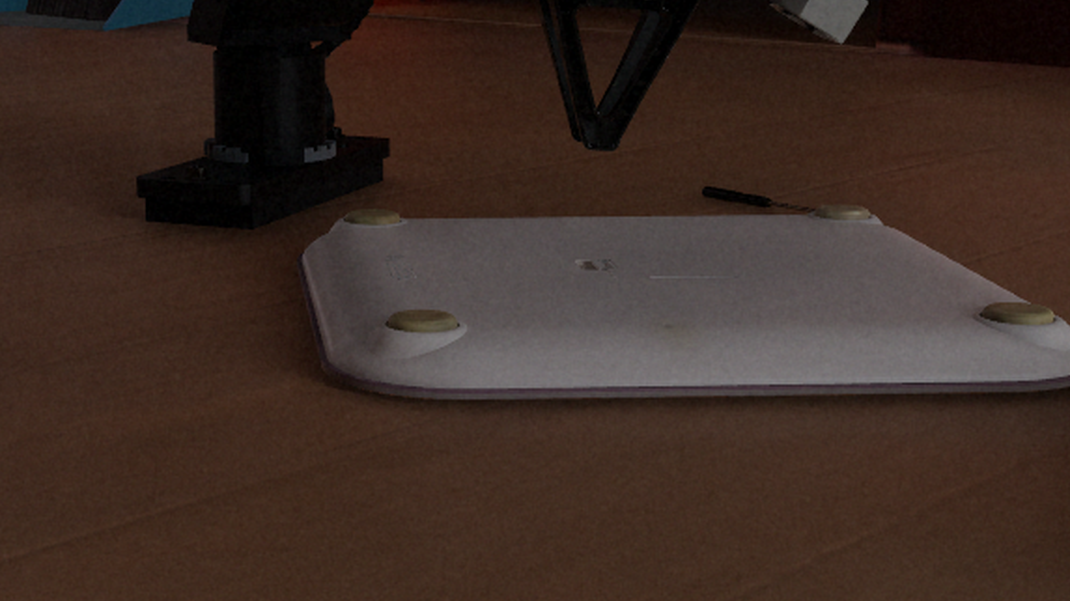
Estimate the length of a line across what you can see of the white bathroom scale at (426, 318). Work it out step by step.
Actual size ≈ 28.5 cm
Edge pixels: (306, 305), (1023, 299)
Apparent size = sqrt((1023 - 306)^2 + (305 - 299)^2) = 717 px
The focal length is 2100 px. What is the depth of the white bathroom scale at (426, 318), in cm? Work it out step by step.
Depth = focal length * actual size / apparent size = 2100 * 28.5 / 717 = 83.5 cm
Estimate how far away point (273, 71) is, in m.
1.135
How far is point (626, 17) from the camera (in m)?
2.393
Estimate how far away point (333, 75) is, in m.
1.806
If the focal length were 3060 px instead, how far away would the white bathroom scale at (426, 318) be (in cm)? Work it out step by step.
Depth = focal length * actual size / apparent size = 3060 * 28.5 / 717 = 121.6 cm
